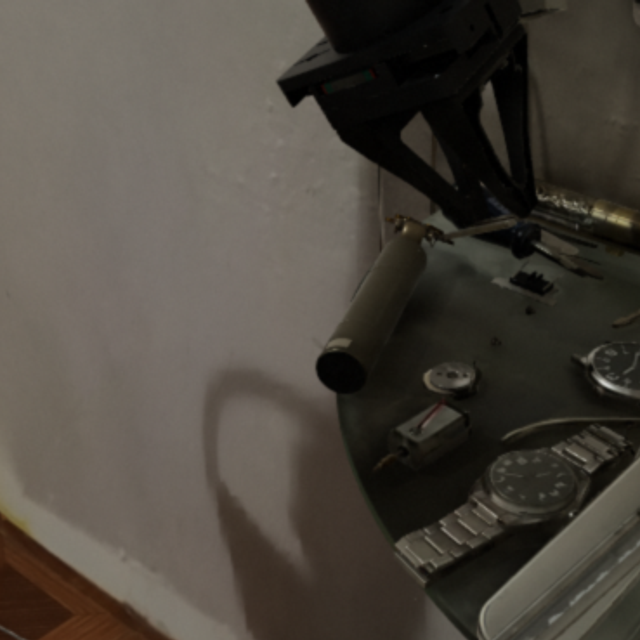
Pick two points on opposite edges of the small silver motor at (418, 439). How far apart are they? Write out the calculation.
Physical span ≈ 2.0 cm
Opposite edges: (407, 420), (432, 461)
Apparent span = √((432 - 407)² + (461 - 420)²) = 48 px
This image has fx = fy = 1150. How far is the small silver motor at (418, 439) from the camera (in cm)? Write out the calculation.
Depth = focal length · physical span / apparent span = 1150 · 2.0 / 48 = 47.9 cm
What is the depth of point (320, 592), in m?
1.040
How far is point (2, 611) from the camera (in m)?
1.362
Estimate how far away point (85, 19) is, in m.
0.875
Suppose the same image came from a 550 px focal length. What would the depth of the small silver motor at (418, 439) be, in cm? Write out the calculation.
Depth = focal length · physical span / apparent span = 550 · 2.0 / 48 = 22.9 cm
